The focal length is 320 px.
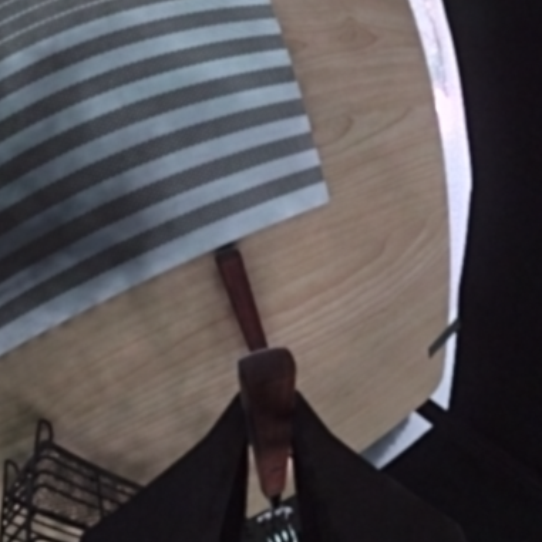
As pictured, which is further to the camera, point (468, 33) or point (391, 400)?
point (468, 33)

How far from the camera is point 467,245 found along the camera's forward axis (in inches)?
40.89

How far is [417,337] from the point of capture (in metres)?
0.305

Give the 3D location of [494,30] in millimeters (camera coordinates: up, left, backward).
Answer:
(745, -682, -604)

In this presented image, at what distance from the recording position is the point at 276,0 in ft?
0.495

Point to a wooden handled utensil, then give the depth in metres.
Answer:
(259, 390), 0.077 metres

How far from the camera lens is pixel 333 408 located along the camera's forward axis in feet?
0.909

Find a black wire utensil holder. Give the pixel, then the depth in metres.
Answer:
(53, 445), 0.139 metres

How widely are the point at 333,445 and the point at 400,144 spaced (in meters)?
0.230

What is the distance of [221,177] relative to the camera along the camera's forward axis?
17.1cm

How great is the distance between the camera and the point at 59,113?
4.81 inches

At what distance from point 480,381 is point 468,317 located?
0.348m

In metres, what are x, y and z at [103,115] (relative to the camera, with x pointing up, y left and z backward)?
(0.080, 0.085, -0.133)

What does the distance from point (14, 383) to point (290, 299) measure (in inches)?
7.74

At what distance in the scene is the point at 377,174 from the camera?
221 millimetres

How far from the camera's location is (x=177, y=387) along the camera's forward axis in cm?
19.9

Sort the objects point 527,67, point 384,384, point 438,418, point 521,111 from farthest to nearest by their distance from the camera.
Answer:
1. point 438,418
2. point 521,111
3. point 527,67
4. point 384,384

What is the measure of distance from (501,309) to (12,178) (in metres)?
1.279

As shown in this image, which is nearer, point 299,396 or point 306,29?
point 299,396
